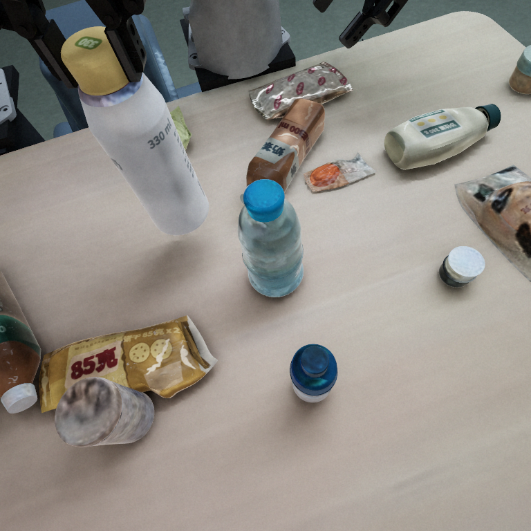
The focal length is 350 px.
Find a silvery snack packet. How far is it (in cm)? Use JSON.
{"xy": [328, 84], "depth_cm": 55.6}
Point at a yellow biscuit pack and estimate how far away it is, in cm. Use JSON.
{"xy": [131, 356], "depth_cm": 37.4}
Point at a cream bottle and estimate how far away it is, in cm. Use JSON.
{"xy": [417, 144], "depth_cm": 45.7}
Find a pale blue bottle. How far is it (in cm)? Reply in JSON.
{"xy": [261, 247], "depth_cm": 32.6}
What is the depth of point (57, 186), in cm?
54.4
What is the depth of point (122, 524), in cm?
33.9
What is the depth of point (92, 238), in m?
0.494
